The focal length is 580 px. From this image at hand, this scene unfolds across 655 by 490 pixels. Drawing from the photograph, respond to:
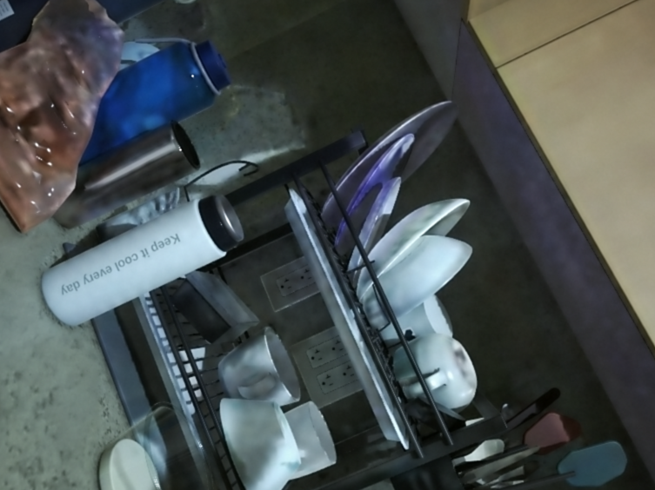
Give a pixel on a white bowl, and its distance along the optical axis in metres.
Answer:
(269,432), 0.697 metres

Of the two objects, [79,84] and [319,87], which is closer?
[79,84]

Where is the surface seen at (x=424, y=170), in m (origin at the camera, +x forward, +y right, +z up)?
(1.018, 0.172, 0.131)

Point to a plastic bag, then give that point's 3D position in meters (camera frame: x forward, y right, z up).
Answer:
(30, 89), at (0.656, -0.337, 0.177)

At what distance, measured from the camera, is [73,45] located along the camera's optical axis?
69.8 cm

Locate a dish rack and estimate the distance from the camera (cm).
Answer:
(350,143), 70.6 cm

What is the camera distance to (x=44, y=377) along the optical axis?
57.8 cm

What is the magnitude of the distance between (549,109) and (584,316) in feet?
1.041

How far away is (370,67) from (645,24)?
1.584ft

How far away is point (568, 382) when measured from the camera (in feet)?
3.014

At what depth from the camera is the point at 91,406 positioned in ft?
2.076

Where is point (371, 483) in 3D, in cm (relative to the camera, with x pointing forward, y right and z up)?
(66.4, 5.1, -27.5)

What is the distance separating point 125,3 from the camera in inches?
29.18

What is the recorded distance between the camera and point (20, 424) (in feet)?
1.696

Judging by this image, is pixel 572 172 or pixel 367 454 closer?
pixel 572 172

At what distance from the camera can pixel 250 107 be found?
43.06 inches

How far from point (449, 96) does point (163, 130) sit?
1.718ft

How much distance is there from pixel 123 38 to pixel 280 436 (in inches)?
21.53

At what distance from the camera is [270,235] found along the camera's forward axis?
3.237 ft
